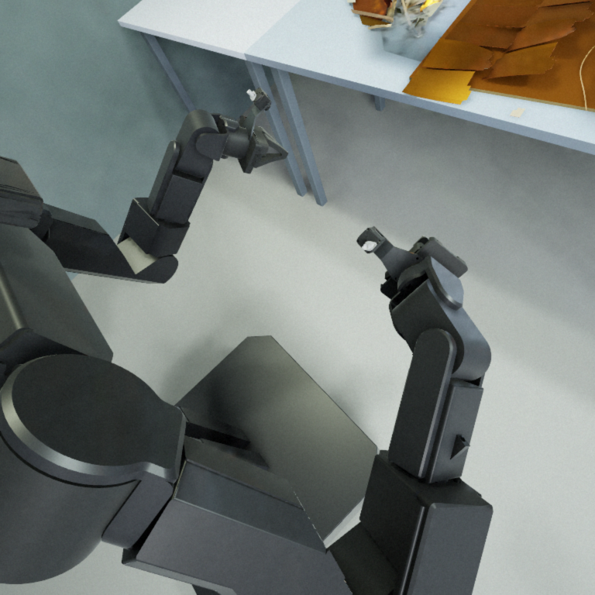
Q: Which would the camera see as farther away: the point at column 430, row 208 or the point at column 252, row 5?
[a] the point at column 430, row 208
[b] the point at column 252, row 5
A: [a] the point at column 430, row 208
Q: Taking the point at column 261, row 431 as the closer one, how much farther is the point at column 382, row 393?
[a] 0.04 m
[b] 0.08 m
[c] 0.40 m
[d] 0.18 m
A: [d] 0.18 m
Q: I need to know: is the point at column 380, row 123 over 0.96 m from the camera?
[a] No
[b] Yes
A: [b] Yes
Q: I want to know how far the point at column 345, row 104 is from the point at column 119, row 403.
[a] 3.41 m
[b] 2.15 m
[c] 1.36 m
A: [b] 2.15 m
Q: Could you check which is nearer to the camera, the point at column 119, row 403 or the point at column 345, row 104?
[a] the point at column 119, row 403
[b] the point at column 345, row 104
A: [a] the point at column 119, row 403
